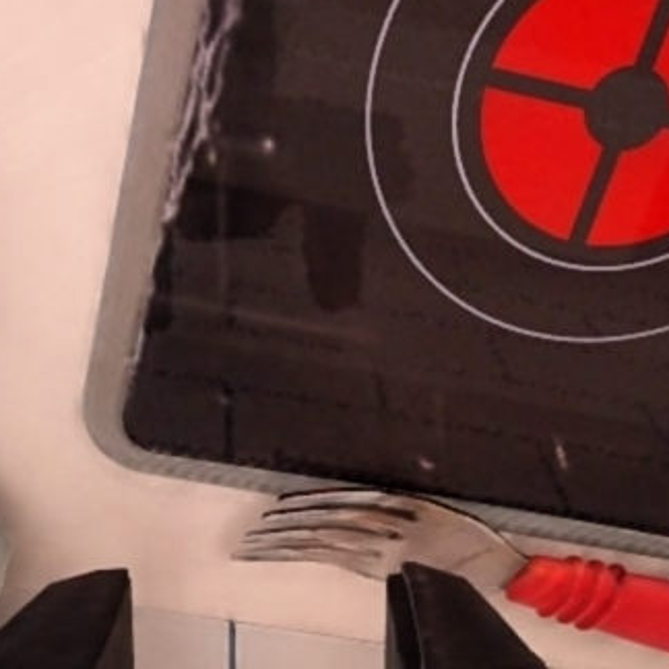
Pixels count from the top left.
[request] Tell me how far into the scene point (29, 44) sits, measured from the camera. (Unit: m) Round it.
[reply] about 0.19 metres
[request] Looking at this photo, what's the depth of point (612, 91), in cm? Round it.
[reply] about 19 centimetres
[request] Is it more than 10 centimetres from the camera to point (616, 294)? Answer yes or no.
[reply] yes
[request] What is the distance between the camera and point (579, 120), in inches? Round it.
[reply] about 8 inches
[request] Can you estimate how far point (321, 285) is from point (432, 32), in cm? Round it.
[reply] about 5 centimetres
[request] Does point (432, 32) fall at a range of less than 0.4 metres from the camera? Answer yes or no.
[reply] yes
